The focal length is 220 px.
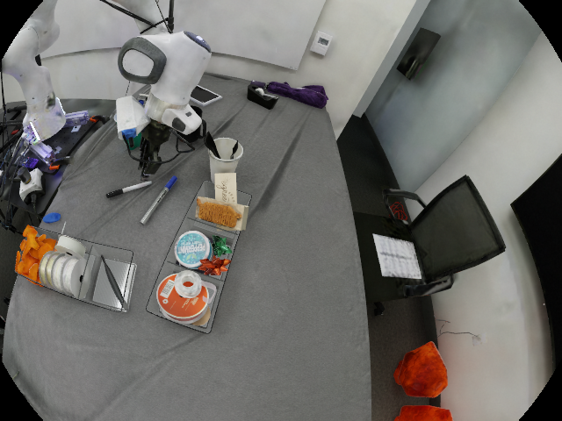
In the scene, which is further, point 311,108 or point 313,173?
point 311,108

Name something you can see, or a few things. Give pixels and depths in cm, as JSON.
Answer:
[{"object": "clear tray", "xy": [122, 280], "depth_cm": 36.7}, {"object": "orange bag", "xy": [428, 378], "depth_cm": 80.0}, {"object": "chair", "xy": [447, 241], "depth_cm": 89.5}]

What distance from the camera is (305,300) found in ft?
1.560

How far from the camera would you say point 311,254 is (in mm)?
551

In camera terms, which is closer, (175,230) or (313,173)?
(175,230)

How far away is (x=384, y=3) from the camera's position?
62.7 centimetres

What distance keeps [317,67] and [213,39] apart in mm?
556

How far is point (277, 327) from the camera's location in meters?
0.422

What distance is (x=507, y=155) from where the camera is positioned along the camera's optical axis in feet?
2.828

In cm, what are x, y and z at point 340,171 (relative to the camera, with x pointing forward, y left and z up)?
(79.2, -22.2, 14.7)

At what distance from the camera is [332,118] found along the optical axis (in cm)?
123.3

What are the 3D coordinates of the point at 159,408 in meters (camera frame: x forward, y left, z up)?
(0.246, 0.231, -0.376)

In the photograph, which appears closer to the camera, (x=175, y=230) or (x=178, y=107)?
(x=178, y=107)

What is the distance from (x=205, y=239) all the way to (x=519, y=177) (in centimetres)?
171.8

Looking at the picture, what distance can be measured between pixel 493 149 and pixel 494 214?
467mm

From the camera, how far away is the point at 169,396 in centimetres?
27.1

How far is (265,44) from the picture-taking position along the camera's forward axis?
856mm

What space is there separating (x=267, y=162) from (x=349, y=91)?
77.2 centimetres
